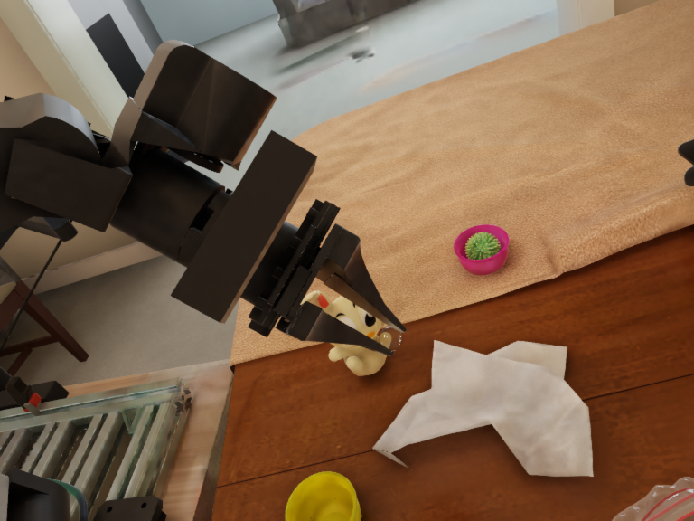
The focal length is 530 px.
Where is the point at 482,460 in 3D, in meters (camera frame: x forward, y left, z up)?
(0.432, -0.111, -0.164)

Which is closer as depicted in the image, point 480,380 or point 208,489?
point 480,380

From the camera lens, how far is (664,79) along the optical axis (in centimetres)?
77.4

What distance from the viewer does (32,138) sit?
0.26 m

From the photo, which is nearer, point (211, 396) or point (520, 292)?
point (520, 292)

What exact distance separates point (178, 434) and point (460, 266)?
0.38 m

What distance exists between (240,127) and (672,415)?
1.265 ft

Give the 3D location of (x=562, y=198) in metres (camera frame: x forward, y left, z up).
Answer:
(0.637, -0.261, 0.075)

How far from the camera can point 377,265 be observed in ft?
2.17

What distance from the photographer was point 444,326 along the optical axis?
55.8 centimetres

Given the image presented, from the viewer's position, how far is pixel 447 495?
0.42 m

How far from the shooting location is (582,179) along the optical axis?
0.66 metres

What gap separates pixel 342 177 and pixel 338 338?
572 millimetres

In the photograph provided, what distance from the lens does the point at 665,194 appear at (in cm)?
53.9

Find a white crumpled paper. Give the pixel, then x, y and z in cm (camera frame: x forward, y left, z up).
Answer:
[506, 398], at (44.4, -13.4, -11.6)

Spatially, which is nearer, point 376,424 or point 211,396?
point 376,424

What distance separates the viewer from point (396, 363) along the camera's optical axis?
54.1cm

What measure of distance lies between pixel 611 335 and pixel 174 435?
1.572ft
